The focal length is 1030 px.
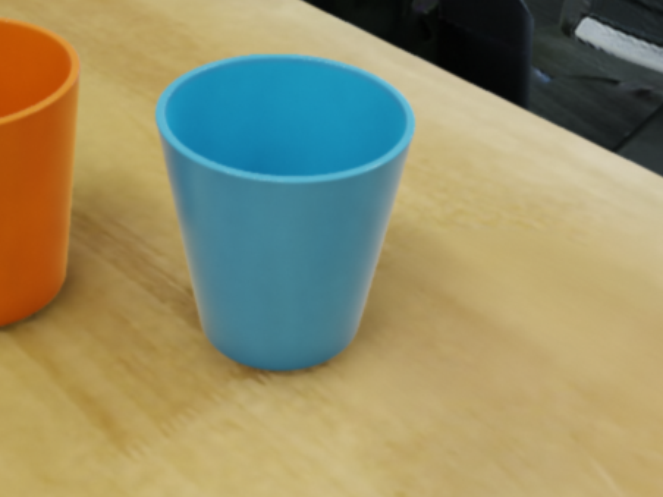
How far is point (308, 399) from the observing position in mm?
331

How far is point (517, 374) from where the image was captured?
0.345 metres

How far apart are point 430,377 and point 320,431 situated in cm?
4.4

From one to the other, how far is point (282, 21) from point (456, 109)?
12.3 cm

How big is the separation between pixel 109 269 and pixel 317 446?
0.112 m

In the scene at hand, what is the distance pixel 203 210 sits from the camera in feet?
0.978

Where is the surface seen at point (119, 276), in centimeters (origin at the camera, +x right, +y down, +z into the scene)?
(-7.6, 1.0, 37.6)

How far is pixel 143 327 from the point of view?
13.97 inches

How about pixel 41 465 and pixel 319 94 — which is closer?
pixel 41 465

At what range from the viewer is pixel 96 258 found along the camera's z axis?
0.384m

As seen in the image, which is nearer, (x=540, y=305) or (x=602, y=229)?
(x=540, y=305)

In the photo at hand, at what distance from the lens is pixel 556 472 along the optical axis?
1.019ft

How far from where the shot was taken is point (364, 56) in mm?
530

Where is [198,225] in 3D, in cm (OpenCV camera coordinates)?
(-3.9, -0.7, 30.5)

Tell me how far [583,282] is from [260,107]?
0.140 meters

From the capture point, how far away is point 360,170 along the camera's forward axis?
28.6cm

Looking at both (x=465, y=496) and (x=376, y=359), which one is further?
(x=376, y=359)
